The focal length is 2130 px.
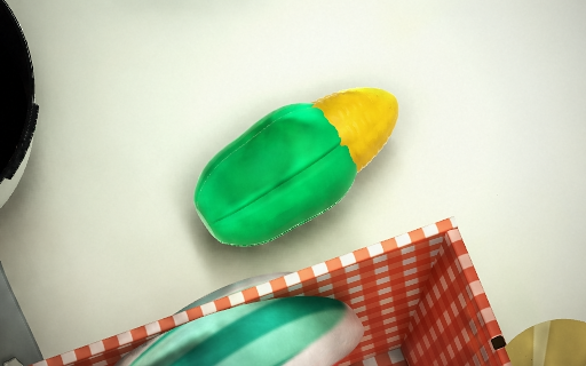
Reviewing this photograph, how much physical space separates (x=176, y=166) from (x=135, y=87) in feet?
0.124

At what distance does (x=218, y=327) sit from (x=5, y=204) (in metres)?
0.153

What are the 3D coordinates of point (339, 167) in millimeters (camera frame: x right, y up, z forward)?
(18, 6, 835)

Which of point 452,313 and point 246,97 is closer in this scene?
point 452,313

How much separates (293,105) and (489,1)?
0.104 metres

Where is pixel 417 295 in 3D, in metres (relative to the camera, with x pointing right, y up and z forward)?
(0.047, -0.043, 0.811)

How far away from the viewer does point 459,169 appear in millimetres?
875

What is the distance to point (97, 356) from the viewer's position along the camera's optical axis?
0.757 meters

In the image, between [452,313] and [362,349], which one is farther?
[362,349]

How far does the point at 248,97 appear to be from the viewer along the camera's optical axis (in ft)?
2.889

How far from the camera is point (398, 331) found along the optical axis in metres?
0.838

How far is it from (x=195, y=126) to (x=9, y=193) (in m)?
0.083

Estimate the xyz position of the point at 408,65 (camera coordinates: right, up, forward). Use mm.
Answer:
(48, 49, 884)

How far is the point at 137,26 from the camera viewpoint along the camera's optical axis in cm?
88.7

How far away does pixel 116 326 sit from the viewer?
2.816ft

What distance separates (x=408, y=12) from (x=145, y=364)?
217 millimetres

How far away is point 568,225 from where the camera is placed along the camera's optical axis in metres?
0.870

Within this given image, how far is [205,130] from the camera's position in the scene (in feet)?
2.878

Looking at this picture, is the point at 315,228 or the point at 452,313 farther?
the point at 315,228

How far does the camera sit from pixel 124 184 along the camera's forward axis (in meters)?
0.872

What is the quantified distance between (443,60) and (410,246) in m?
0.141
